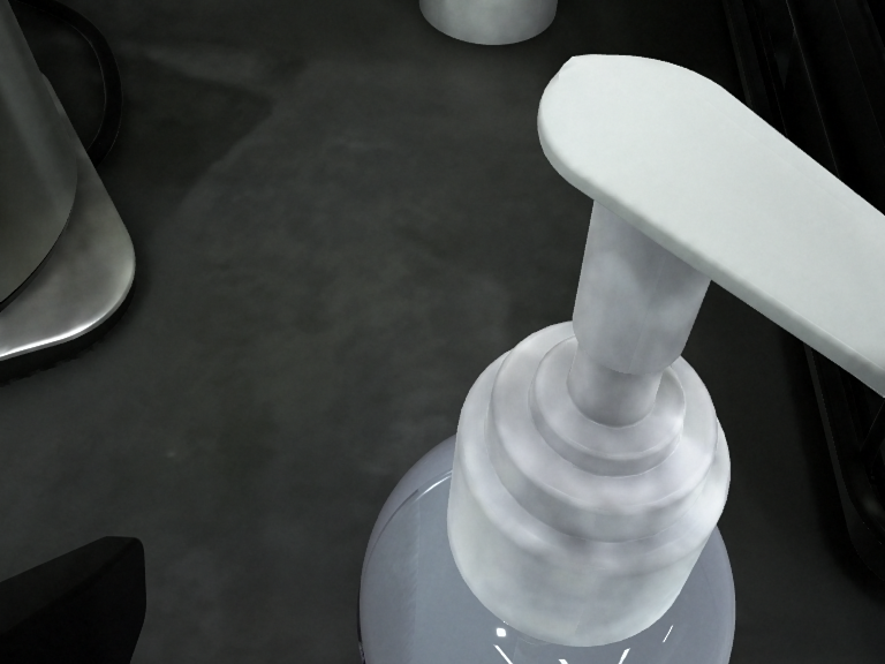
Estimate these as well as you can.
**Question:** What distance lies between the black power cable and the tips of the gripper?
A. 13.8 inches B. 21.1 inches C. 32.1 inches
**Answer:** A

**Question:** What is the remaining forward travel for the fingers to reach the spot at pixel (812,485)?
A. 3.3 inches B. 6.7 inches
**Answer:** B

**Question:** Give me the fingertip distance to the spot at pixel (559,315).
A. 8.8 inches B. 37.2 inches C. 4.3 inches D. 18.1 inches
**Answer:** A

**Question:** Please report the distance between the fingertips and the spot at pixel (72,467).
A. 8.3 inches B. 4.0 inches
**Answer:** A

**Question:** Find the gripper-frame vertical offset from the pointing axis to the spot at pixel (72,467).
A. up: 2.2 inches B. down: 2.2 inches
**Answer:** B

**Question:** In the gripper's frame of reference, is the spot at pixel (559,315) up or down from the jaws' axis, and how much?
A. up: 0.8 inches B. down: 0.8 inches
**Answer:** B

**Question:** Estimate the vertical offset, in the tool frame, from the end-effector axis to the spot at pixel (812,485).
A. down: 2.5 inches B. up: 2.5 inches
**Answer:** A

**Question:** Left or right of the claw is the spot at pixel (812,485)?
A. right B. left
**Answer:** A

